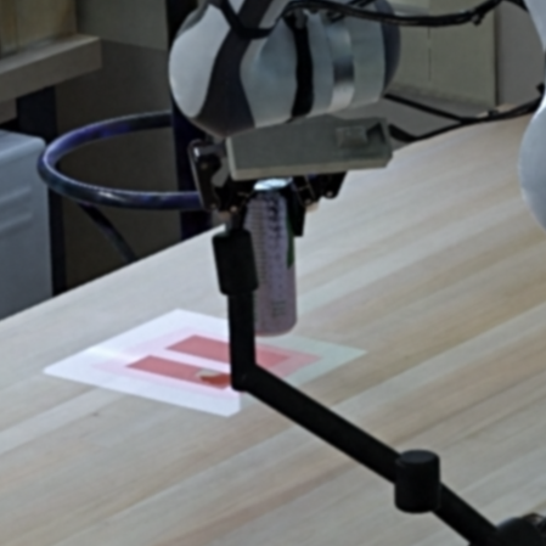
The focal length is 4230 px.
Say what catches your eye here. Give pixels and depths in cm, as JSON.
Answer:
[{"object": "film sheet", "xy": [129, 364], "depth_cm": 368.8}]

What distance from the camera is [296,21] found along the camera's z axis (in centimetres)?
330.6

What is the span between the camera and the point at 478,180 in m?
4.16

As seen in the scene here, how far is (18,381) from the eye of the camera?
144.03 inches

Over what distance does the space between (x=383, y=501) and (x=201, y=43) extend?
1.293 ft

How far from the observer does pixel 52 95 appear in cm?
475.5

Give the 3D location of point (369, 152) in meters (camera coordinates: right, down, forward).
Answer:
(0.078, -0.098, 3.433)

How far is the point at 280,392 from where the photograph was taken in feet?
8.11

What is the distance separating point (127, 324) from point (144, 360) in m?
0.10

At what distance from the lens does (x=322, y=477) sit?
3.42 metres

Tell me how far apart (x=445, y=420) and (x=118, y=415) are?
277 millimetres

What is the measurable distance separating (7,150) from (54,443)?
1.10 m

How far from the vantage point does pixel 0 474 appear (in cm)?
344.6

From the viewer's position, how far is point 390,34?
3337 mm

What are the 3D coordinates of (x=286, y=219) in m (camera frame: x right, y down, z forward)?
(0.011, -0.045, 3.586)
